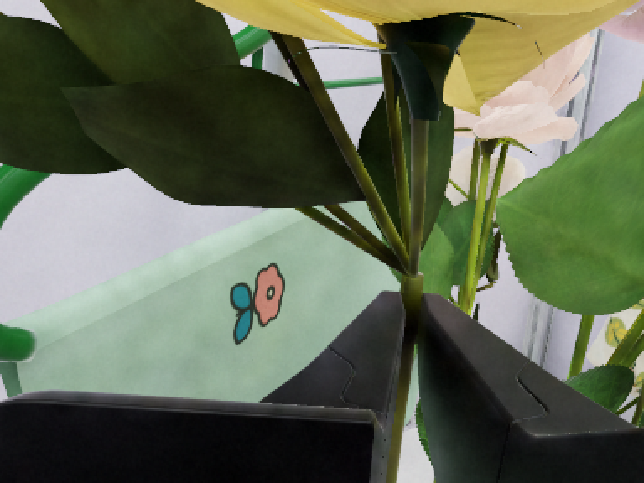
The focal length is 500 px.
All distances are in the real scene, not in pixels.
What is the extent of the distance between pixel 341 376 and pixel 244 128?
0.112 feet

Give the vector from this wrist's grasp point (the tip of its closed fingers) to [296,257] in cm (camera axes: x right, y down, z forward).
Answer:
(-3.1, -0.8, 15.9)

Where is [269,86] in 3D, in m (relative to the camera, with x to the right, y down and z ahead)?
(-0.006, -0.019, 0.063)

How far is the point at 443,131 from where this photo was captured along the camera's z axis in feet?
0.282

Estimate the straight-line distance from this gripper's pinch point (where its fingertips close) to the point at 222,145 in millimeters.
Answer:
60

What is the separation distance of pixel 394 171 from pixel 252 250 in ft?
0.509

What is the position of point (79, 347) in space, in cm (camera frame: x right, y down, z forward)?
(-7.7, 3.4, 16.7)

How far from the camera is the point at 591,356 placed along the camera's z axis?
602 mm

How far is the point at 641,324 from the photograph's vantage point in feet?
0.463

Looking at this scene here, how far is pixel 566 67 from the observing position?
0.167 metres

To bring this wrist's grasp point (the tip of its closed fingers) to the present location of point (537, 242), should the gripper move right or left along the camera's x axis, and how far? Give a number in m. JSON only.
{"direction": "right", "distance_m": 0.029}

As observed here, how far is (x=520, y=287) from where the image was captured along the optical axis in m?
0.706

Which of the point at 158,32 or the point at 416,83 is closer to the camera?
the point at 416,83

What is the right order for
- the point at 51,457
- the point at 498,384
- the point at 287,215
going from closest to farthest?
the point at 51,457 < the point at 498,384 < the point at 287,215

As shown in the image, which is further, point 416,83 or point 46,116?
point 46,116

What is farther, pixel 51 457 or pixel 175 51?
pixel 175 51

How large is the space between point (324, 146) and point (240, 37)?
149 mm

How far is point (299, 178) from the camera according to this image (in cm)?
7.4

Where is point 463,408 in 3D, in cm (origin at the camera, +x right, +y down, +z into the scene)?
(2.0, 2.4, 7.0)

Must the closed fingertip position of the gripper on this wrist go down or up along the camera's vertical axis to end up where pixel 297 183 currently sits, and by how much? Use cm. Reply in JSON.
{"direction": "up", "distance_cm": 2.5}

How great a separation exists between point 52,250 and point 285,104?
41.2 cm

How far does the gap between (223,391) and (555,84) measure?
18.9 centimetres

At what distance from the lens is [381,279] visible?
1.225 ft

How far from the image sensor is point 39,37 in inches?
2.63

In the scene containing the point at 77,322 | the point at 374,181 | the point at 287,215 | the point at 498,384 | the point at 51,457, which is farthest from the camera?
the point at 287,215

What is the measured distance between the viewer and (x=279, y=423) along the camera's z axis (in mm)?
33

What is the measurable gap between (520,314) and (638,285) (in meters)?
0.668
